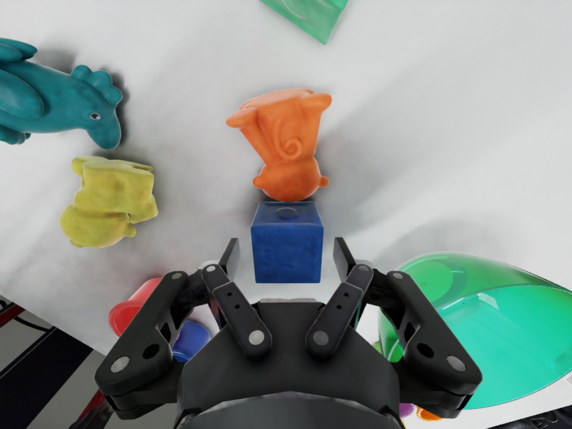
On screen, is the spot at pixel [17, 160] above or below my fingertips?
above
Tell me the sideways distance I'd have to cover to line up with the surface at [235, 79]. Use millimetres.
left: 40 mm
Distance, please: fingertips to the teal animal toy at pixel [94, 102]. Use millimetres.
approx. 173 mm
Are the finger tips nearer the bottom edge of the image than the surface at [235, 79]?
yes
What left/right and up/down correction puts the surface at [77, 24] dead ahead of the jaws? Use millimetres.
left: 150 mm, up: 158 mm
